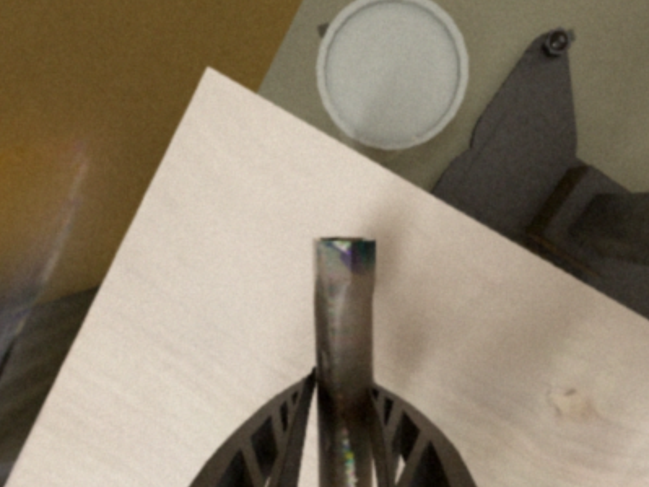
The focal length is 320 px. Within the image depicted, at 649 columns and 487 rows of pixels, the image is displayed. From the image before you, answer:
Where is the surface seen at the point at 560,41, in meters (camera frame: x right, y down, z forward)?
(0.560, -0.478, 0.693)

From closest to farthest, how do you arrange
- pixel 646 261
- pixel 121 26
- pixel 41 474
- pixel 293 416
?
pixel 293 416
pixel 41 474
pixel 121 26
pixel 646 261

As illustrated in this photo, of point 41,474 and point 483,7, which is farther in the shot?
point 483,7

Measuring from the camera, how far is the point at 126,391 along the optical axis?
20.2 cm

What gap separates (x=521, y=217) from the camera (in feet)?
2.645

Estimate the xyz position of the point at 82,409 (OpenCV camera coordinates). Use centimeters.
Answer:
(-14.3, 9.9, 20.6)

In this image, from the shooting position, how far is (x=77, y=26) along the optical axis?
0.387 m

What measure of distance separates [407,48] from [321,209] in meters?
0.436

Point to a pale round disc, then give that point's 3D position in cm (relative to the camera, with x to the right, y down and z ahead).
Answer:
[418,69], at (15.0, -27.4, 48.1)

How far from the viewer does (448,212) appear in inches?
6.71

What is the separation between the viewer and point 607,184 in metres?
0.703

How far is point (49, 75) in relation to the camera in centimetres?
39.0

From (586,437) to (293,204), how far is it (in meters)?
0.223

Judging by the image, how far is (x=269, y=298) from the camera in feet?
0.612

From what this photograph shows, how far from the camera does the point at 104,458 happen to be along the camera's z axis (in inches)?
8.24

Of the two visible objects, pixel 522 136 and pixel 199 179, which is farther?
pixel 522 136

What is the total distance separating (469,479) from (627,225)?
2.496ft

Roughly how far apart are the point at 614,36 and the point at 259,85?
3.158 ft
